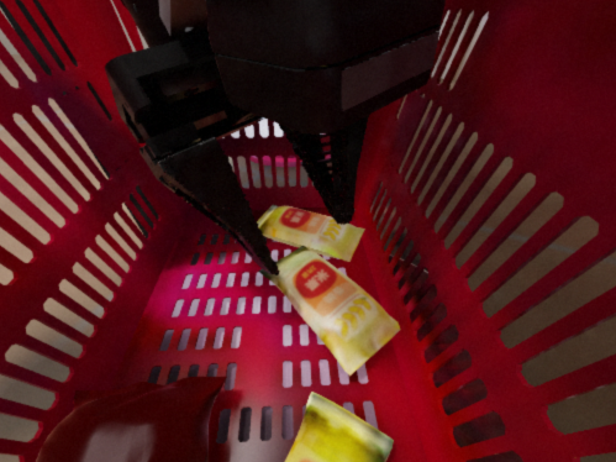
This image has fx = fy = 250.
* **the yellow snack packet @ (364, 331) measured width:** 42 mm
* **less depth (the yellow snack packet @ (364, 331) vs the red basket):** the red basket
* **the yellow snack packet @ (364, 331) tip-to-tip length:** 95 mm
